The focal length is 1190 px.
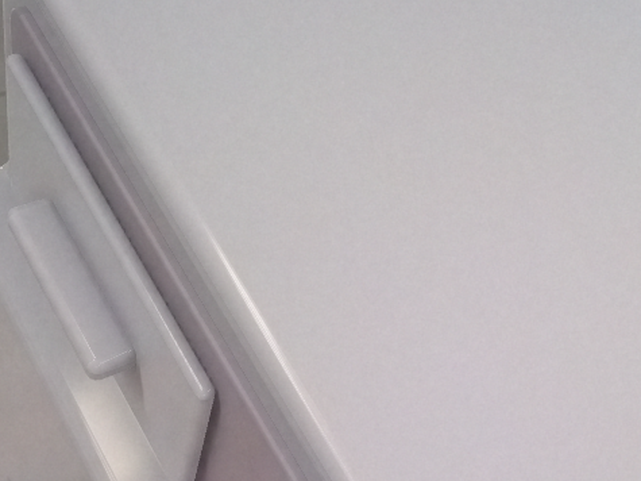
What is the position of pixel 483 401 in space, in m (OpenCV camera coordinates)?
(0.030, 0.030, 0.216)

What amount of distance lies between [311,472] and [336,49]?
0.096 meters

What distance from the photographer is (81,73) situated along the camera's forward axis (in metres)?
0.254

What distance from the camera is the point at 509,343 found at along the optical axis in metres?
0.225

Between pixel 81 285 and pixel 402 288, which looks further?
pixel 81 285

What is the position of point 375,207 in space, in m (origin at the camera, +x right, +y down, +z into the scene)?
(0.011, -0.007, 0.239)

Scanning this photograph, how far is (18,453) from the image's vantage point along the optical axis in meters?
0.386

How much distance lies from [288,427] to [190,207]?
0.046m

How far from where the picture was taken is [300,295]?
0.223 meters

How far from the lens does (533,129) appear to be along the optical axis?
26.1cm

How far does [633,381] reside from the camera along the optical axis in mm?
226

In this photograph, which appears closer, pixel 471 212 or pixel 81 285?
pixel 471 212

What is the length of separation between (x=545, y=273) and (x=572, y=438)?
3.7cm

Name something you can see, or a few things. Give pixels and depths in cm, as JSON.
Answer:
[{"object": "washing machine soap drawer", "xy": [180, 400], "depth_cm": 25.0}]

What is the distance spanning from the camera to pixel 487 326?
22.7 cm

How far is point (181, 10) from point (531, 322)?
0.101 metres

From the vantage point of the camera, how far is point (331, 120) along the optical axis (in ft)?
0.823

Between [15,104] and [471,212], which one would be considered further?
[15,104]
